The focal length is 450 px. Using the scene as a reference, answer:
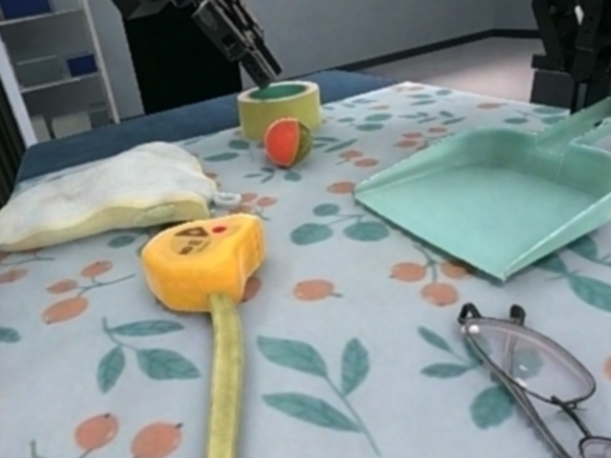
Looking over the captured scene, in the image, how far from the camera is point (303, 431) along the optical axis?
0.201 metres

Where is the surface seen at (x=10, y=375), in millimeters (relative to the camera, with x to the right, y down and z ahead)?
(-169, 84, 227)

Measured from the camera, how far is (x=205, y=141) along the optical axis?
574 millimetres

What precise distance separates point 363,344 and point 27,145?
1.029 metres

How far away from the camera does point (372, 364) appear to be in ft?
0.770

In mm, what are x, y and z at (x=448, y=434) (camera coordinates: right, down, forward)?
(55, 84, 202)

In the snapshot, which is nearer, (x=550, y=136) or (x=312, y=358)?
(x=312, y=358)

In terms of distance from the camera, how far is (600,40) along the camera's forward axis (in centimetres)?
36.3

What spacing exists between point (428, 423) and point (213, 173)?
34.0 centimetres

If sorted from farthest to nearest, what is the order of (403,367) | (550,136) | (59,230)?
(550,136) → (59,230) → (403,367)

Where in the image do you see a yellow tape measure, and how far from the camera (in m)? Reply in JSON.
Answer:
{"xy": [172, 270], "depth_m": 0.254}

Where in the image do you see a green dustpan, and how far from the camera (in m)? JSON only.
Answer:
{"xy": [471, 201], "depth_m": 0.357}

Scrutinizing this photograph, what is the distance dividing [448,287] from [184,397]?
0.165m

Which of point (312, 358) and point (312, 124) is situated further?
point (312, 124)

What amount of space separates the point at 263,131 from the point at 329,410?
393 mm

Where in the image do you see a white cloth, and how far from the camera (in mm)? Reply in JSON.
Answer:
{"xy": [173, 176], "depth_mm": 407}

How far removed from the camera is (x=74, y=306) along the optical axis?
281 mm

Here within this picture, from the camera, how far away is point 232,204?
396 mm

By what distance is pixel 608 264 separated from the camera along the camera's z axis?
300 millimetres

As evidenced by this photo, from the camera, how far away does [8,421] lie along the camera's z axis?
0.201 meters
